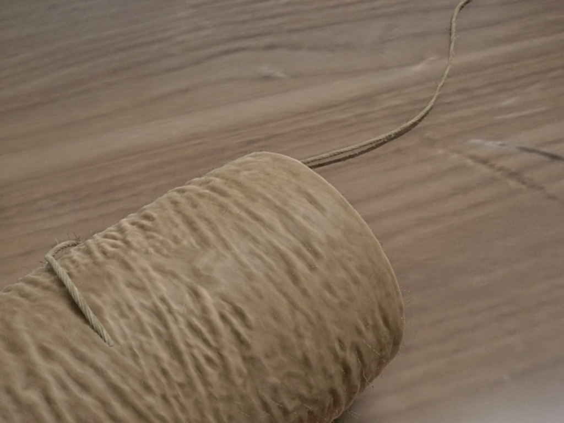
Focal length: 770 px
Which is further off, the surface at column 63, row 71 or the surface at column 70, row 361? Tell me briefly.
The surface at column 63, row 71 is deeper.
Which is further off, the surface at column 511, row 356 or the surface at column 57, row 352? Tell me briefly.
The surface at column 511, row 356 is deeper.
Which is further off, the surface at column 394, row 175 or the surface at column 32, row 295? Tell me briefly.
The surface at column 394, row 175 is deeper.
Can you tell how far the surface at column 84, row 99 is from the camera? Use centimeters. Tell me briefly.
Roughly 31.1 centimeters.
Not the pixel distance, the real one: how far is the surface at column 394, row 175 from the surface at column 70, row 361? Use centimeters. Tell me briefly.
Somewhere around 15.7 centimeters.
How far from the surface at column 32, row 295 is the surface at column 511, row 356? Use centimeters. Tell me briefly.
That's roughly 14.1 centimeters.
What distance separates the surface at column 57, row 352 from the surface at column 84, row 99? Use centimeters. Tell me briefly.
I'd say 17.8 centimeters.
